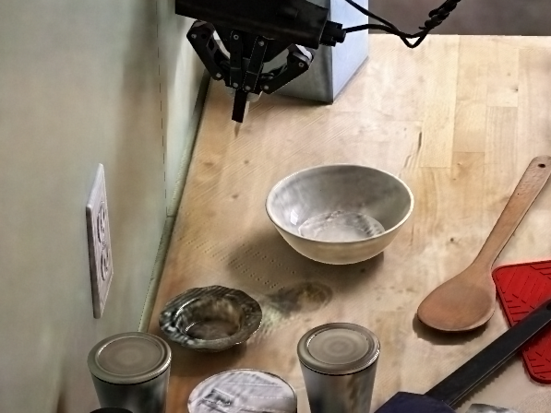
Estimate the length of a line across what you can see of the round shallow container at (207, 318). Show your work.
Actual span ≈ 9.5 cm
Opposite edges: (159, 325), (261, 312)
Span in pixels = √((261 − 159)² + (325 − 312)²) = 103 px
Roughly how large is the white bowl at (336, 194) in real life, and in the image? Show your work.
Actual span ≈ 13.7 cm
Opposite edges: (267, 213), (410, 213)
Span in pixels = 410 − 267 = 143 px
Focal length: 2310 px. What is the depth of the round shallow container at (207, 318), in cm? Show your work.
Distance from the camera = focal length × actual span / span in pixels = 2310 × 9.5 / 103 = 213.1 cm
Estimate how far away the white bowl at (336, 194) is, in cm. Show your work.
Distance from the camera = focal length × actual span / span in pixels = 2310 × 13.7 / 143 = 221.3 cm
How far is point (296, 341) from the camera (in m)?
2.120
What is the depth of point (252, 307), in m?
2.132
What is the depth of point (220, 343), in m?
2.086
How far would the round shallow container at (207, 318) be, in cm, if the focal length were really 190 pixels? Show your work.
Distance from the camera = focal length × actual span / span in pixels = 190 × 9.5 / 103 = 17.5 cm
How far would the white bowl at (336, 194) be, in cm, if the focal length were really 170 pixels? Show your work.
Distance from the camera = focal length × actual span / span in pixels = 170 × 13.7 / 143 = 16.3 cm
